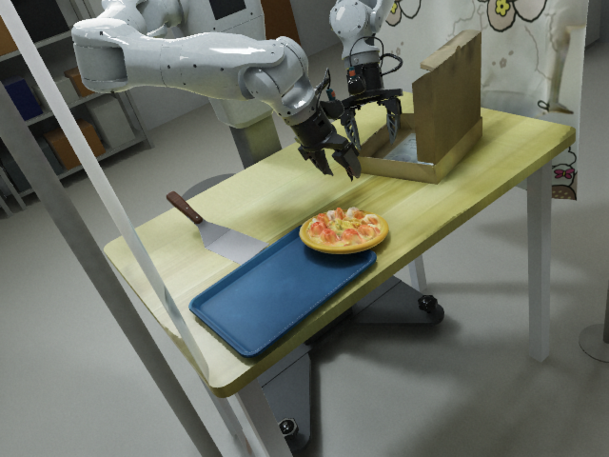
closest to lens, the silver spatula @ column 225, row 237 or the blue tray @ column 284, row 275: The blue tray
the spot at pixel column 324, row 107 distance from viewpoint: 0.95 m
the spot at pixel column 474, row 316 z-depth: 1.72 m
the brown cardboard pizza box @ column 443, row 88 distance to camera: 0.98 m
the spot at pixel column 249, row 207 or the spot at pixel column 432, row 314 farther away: The spot at pixel column 432, row 314
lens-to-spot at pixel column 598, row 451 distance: 1.26 m
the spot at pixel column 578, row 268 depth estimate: 1.78 m
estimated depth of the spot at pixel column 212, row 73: 0.85 m
